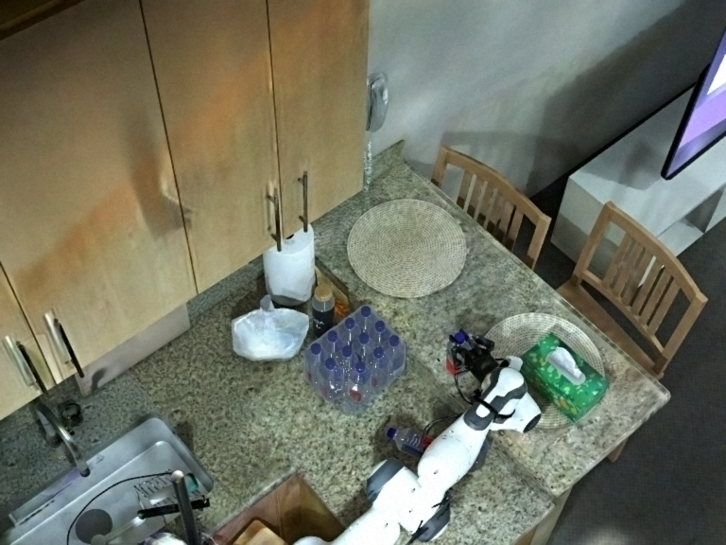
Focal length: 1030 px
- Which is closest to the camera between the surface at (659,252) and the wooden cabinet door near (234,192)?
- the wooden cabinet door near (234,192)
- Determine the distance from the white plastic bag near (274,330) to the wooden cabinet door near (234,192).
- 2.5 feet
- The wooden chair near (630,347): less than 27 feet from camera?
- yep
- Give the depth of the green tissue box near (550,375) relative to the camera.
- 9.7 feet
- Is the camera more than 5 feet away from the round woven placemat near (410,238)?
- yep
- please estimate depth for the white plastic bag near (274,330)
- 10.2 feet
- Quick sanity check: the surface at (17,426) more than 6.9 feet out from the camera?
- yep
